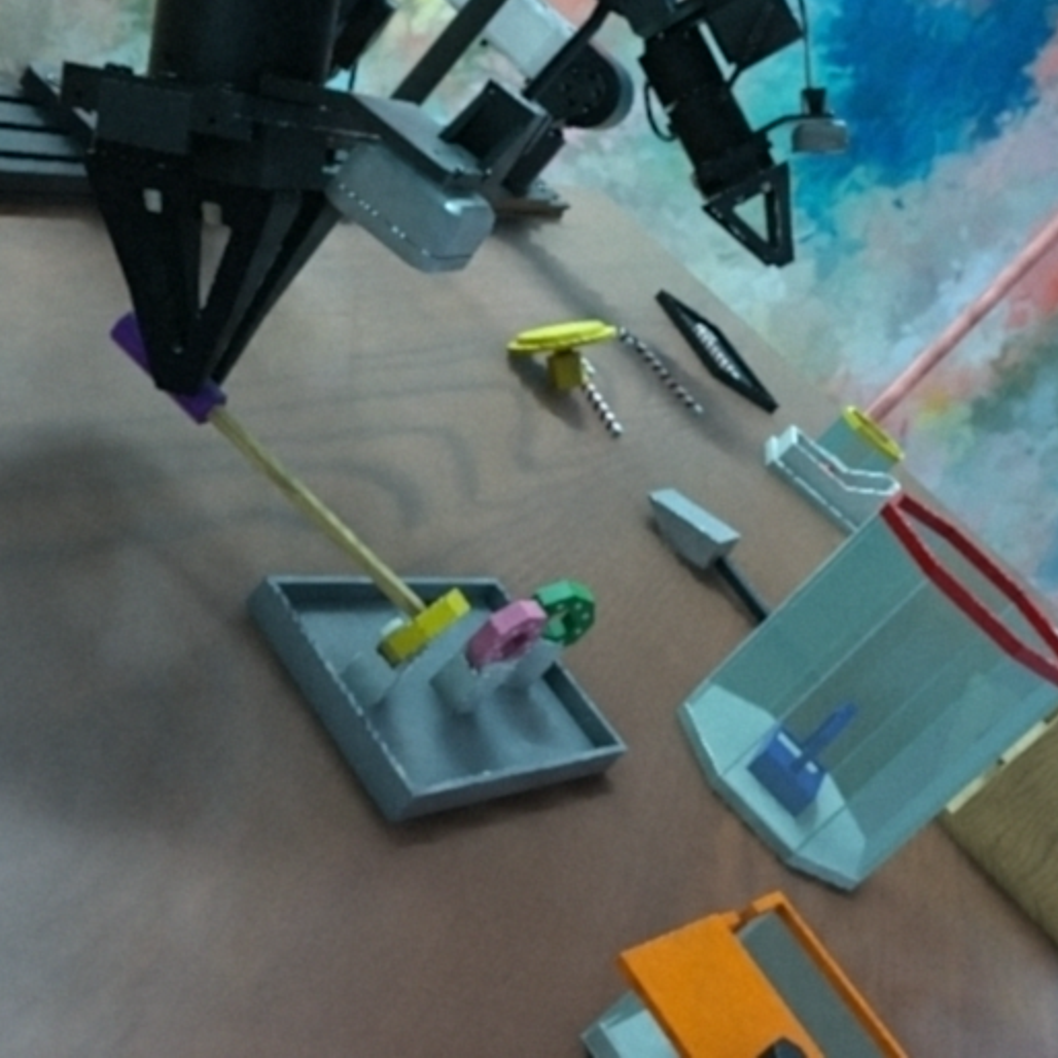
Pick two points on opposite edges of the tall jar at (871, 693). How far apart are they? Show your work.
Physical size ≈ 10.7 cm
Edges: (782, 604), (966, 788)
Size in pixels = √((966 - 782)² + (788 - 604)²) = 260 px
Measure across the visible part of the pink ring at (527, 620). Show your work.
Physical size ≈ 3.1 cm
Edges: (473, 668), (537, 605)
Size in pixels = √((537 - 473)² + (668 - 605)²) = 90 px
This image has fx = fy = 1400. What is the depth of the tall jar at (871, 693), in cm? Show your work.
Depth = focal length · physical size / size in pixels = 1400 · 10.7 / 260 = 57.6 cm
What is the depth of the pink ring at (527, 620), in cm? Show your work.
Depth = focal length · physical size / size in pixels = 1400 · 3.1 / 90 = 48.2 cm
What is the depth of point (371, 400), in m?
0.680
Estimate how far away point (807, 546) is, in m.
1.044
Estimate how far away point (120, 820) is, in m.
0.351
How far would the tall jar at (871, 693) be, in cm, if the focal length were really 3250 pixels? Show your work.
Depth = focal length · physical size / size in pixels = 3250 · 10.7 / 260 = 133.8 cm
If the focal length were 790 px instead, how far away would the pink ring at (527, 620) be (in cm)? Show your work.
Depth = focal length · physical size / size in pixels = 790 · 3.1 / 90 = 27.2 cm
